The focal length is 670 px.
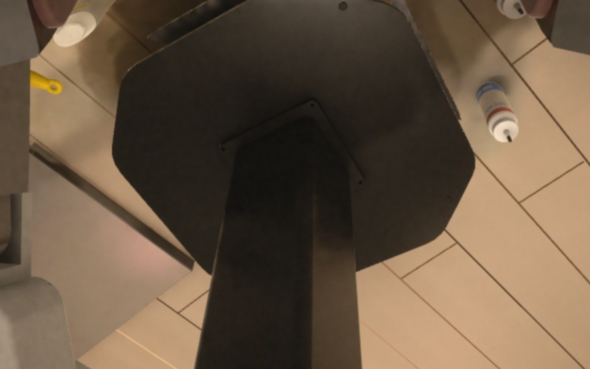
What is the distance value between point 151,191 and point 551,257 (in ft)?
3.021

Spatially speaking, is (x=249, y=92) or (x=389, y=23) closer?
(x=389, y=23)

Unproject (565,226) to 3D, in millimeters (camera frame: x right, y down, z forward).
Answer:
(590, 91, 1460)

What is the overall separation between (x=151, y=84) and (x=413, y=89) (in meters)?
0.393

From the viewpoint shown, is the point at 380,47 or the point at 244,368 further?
the point at 380,47

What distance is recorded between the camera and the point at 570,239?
148.0 cm

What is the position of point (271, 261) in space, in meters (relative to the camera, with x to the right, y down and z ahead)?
(-0.027, 0.088, 0.770)

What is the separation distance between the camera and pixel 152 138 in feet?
3.487

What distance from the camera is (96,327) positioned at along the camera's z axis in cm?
163.3

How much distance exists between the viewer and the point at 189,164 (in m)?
1.088

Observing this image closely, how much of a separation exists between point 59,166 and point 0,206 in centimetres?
118.9

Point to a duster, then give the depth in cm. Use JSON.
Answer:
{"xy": [46, 84], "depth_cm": 79.0}

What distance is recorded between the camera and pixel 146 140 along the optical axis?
1.065 metres

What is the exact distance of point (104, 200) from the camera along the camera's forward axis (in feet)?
4.713

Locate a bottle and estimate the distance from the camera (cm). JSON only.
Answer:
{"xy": [490, 98], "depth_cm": 122.0}

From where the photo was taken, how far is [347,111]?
1025 millimetres

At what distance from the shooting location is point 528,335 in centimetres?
165.5

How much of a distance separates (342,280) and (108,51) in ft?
2.310

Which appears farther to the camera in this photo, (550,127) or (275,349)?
(550,127)
